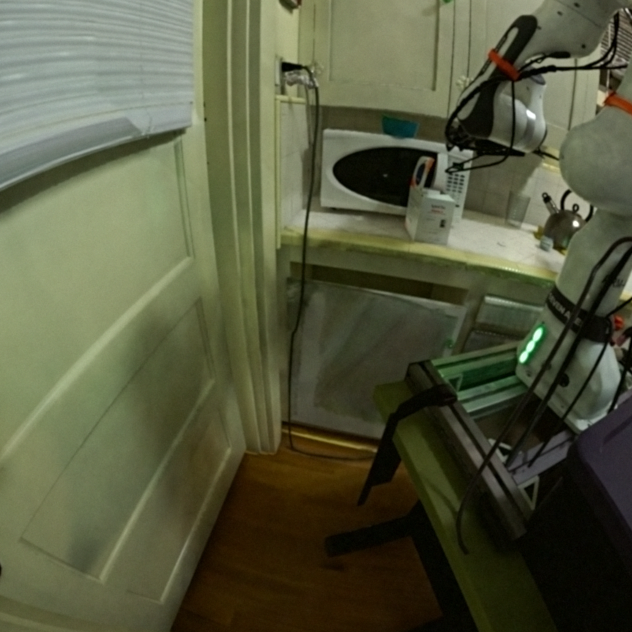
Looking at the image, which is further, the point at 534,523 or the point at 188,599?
the point at 188,599

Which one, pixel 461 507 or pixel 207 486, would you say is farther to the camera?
pixel 207 486

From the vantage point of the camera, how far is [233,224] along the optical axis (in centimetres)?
71.4

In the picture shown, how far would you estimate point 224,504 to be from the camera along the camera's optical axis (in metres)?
1.074

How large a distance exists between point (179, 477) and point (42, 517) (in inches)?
17.48

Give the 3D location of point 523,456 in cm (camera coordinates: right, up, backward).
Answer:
(26.8, -17.9, -33.7)

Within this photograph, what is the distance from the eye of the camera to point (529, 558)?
241mm

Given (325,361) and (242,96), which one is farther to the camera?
(325,361)

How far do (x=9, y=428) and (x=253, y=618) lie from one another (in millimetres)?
977

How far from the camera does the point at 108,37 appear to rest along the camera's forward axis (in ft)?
0.827

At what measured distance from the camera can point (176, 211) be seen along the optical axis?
58.9 cm

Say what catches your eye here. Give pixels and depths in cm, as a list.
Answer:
- tea box (436,227): 81.6 cm
- cabinet door (395,36): 67.6 cm

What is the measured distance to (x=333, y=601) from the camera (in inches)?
31.33

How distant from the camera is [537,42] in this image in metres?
0.289

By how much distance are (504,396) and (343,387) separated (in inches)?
29.10

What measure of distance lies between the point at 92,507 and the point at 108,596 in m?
0.242

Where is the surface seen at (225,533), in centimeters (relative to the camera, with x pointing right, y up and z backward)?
(-32.1, -79.1, -97.8)

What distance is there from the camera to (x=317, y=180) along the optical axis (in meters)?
1.214
